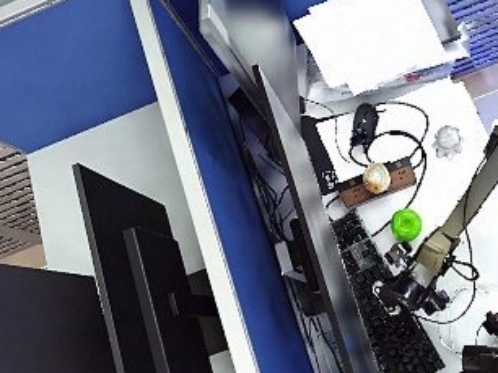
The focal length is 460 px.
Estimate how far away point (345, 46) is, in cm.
117.0
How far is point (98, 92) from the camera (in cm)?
123.7
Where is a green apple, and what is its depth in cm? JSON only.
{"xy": [402, 219], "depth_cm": 110.4}
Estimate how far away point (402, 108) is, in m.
1.235
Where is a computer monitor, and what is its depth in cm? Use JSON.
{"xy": [297, 258], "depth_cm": 83.2}
